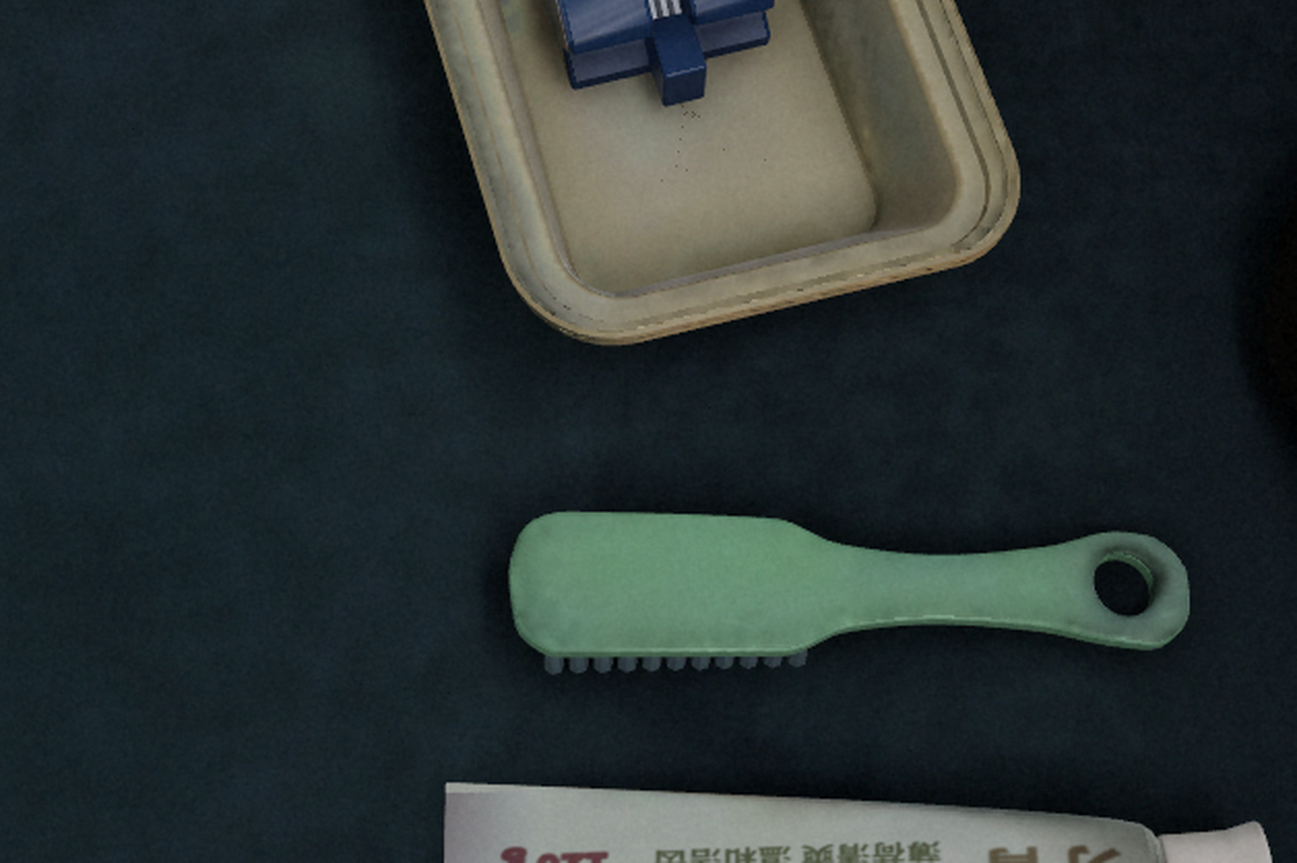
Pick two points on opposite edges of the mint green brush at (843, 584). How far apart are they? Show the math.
Physical size ~ 16.6 cm
Endpoints: (510, 594), (1187, 575)
Size in pixels = sqrt((1187 - 510)**2 + (594 - 575)**2) = 677 px
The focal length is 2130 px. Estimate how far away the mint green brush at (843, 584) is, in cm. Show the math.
Distance = focal length * physical size / size in pixels = 2130 * 16.6 / 677 = 52.2 cm
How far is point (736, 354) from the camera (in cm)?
54.7
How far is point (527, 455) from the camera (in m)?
0.532
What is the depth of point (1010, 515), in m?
0.533
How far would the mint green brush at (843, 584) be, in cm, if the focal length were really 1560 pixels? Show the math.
Distance = focal length * physical size / size in pixels = 1560 * 16.6 / 677 = 38.3 cm
